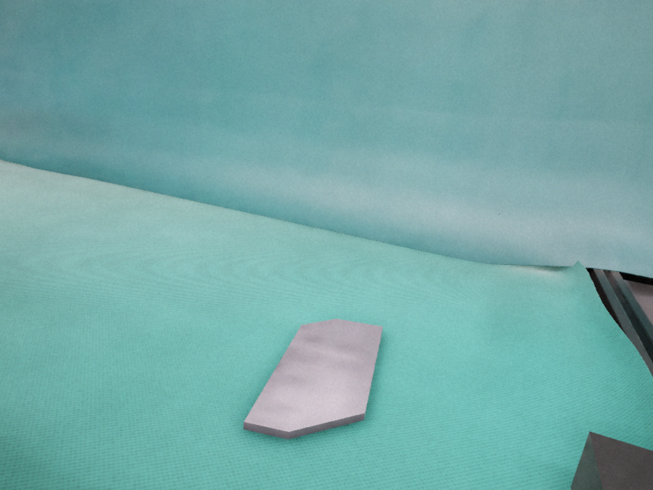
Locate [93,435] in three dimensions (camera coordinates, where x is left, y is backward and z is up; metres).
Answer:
(0.088, -0.166, -0.072)

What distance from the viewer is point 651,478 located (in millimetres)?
120

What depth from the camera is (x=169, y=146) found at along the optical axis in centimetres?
54.1

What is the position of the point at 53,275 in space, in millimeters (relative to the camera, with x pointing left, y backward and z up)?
(182, -294, -20)

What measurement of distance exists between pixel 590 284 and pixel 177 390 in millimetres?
275

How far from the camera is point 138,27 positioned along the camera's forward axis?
1.742 ft

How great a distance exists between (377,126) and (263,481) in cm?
35.7

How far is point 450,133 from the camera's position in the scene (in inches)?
16.33

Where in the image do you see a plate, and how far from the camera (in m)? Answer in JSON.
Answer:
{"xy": [314, 389], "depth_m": 0.198}

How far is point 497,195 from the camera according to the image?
0.404 meters

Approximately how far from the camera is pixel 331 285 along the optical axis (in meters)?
0.324

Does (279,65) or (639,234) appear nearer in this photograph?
(639,234)

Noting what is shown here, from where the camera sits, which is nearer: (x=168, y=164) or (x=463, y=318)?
(x=463, y=318)

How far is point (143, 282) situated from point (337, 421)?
0.178 meters

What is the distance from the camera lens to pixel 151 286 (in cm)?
29.2

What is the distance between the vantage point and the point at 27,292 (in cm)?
26.7

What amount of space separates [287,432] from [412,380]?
0.246 feet

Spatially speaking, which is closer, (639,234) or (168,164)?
(639,234)
